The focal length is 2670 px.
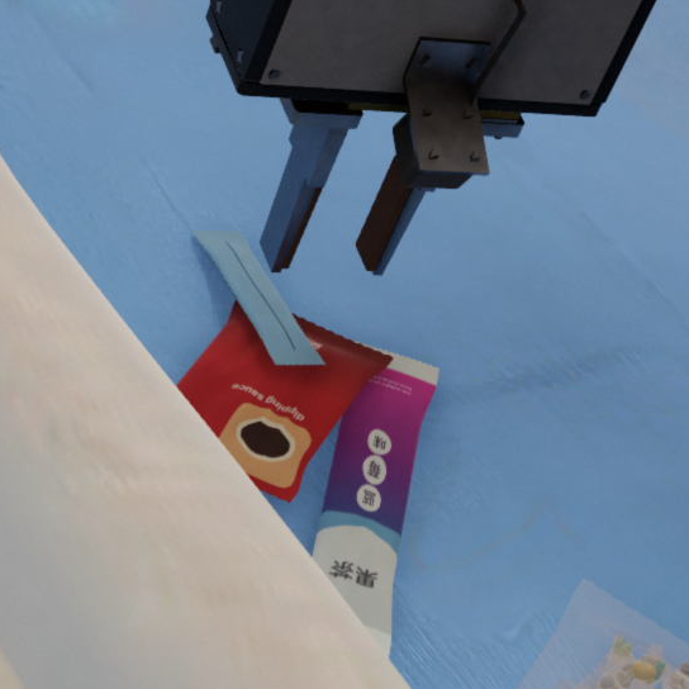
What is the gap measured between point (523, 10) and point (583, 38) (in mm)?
42

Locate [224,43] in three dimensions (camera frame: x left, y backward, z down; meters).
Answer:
(0.041, -0.910, -0.102)

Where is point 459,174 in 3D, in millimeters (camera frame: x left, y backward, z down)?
(-39, -913, -58)

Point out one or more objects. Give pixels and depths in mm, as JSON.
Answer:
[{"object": "light blue stick sachet", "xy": [250, 284], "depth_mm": 1042}]

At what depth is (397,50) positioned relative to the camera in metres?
0.907

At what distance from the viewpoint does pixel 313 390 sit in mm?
1006

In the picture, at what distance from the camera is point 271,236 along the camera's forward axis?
989mm

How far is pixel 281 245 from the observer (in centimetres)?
98.1

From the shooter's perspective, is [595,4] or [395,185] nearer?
[595,4]

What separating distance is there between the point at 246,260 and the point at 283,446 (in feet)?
0.351

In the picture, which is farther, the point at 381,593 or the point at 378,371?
the point at 378,371

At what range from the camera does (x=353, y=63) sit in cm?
90.6

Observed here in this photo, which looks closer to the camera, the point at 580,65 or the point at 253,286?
the point at 580,65

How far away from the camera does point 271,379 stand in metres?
1.006

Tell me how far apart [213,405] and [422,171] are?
137mm

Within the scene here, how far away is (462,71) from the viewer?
921 mm

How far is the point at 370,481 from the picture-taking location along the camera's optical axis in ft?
3.246

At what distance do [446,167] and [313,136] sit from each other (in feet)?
0.208
